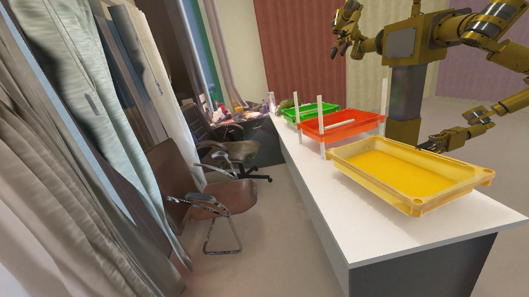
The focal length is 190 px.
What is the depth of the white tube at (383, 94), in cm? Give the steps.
Actual span ~ 20.7 cm
Edge pixels: (382, 115), (385, 78)
Span in pixels = sqrt((385 - 382)**2 + (115 - 78)**2) = 37 px
Depth = focal length * actual span / span in pixels = 190 * 20.7 / 37 = 106.3 cm
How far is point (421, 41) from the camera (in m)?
1.037
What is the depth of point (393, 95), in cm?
133.0
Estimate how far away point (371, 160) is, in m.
0.879
